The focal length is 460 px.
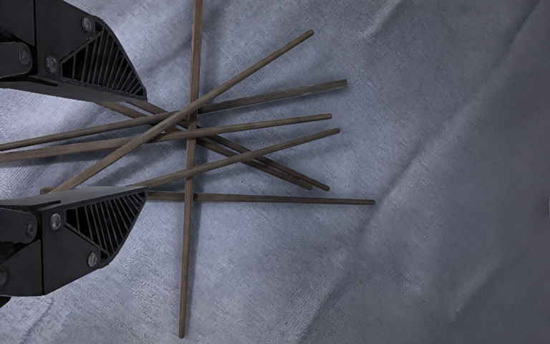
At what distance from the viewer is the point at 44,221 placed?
0.417 ft

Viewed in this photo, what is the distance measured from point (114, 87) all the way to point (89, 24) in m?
0.025

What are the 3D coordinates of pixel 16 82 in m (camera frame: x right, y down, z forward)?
(-0.072, -0.025, 0.127)

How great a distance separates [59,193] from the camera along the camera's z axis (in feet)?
0.555

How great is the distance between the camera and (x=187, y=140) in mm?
325

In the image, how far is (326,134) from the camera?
1.103 feet

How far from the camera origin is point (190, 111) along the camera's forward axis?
0.311 metres

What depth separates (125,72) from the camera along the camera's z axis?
0.582 feet

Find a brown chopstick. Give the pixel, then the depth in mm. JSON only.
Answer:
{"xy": [183, 112], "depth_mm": 310}

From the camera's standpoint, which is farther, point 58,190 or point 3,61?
point 58,190

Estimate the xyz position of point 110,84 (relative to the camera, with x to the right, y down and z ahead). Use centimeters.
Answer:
(-5.8, -3.1, 16.4)

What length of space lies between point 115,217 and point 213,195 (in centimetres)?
17.3

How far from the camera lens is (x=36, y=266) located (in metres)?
0.125

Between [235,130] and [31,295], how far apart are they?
0.214m

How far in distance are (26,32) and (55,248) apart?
2.34 inches

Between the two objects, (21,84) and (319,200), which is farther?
(319,200)

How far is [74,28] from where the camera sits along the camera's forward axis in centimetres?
14.1

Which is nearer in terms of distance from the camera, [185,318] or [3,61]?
[3,61]
